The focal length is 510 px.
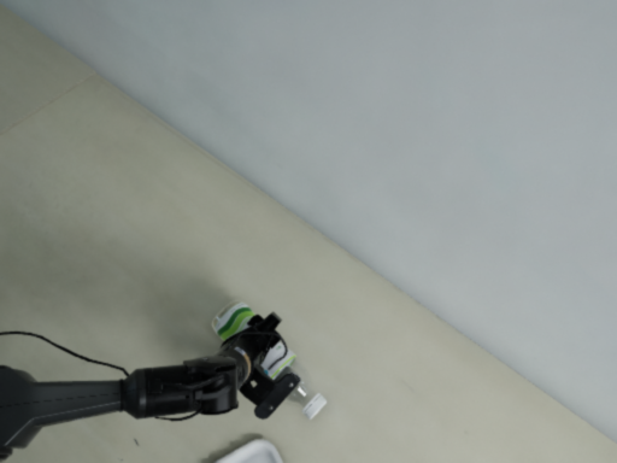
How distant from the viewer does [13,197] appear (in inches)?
38.84

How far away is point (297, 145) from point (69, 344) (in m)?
0.509

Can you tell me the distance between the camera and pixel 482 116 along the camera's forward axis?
56.6cm

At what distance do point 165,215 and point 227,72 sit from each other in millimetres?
320

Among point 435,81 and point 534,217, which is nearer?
point 435,81

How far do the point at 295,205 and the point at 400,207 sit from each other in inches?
10.61

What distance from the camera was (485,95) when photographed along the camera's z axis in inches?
21.44

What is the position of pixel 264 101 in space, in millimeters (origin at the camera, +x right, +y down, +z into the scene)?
(-70, -205, 812)

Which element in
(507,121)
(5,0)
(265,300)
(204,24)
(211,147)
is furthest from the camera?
(5,0)

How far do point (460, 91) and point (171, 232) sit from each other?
62.1cm

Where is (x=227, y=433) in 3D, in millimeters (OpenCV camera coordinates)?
(-131, 324, 825)

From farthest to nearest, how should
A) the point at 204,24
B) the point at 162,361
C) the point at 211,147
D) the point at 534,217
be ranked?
the point at 211,147 > the point at 162,361 > the point at 204,24 > the point at 534,217

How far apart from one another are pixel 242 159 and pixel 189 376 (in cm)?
50.2

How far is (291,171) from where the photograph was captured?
3.005 feet

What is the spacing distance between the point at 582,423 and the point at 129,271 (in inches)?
33.09

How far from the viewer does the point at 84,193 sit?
1.004 meters

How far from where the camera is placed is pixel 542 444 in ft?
2.826

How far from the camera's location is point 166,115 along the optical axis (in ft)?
3.523

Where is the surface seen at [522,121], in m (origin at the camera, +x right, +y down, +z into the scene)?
(0.224, -0.115, 0.538)

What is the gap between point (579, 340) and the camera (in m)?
0.740

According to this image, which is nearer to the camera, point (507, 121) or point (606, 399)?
point (507, 121)

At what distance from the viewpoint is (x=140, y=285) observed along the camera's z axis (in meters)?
0.927
